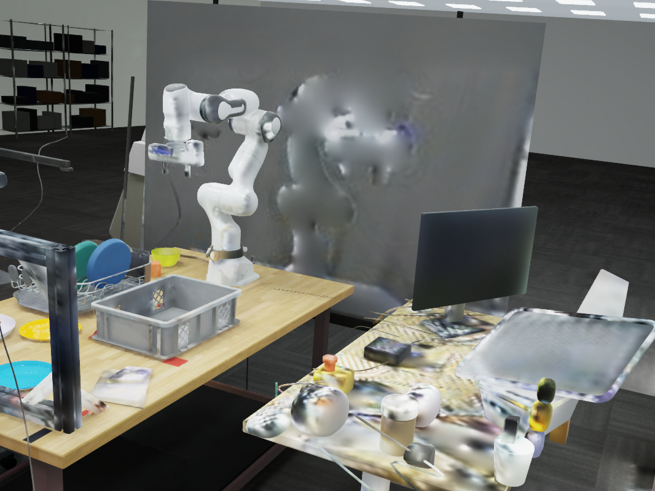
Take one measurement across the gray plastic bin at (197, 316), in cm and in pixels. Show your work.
Actual size: about 45.8 cm
Edges: (100, 341), (241, 291)
Size in pixels = sqrt((241 - 100)^2 + (341 - 291)^2) = 150 px
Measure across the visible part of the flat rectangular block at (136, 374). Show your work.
Actual size: about 9.9 cm
Edges: (113, 374), (151, 374)
Size in pixels = 151 - 113 = 38 px
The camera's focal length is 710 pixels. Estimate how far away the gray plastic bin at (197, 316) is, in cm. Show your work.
Distance from the camera = focal length * actual size / size in pixels = 710 * 45.8 / 150 = 216.8 cm
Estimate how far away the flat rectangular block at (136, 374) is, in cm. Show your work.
Distance from the camera = focal length * actual size / size in pixels = 710 * 9.9 / 38 = 185.0 cm
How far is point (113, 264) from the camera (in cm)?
246.4
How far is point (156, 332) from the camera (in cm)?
206.6
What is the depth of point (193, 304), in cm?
245.5
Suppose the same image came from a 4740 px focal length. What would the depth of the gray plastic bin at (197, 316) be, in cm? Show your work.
Distance from the camera = focal length * actual size / size in pixels = 4740 * 45.8 / 150 = 1447.3 cm
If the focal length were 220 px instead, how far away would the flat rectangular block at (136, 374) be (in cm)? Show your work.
Distance from the camera = focal length * actual size / size in pixels = 220 * 9.9 / 38 = 57.3 cm
